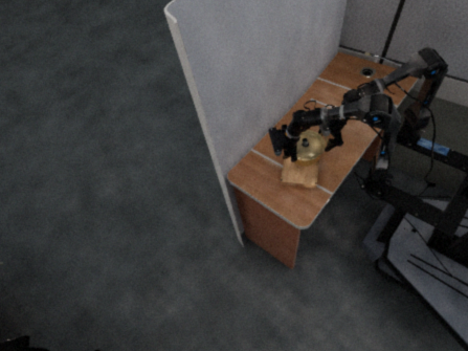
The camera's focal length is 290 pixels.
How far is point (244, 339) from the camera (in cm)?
167.3
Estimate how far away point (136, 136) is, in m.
2.62
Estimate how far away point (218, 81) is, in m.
0.97
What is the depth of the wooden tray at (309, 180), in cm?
124.1
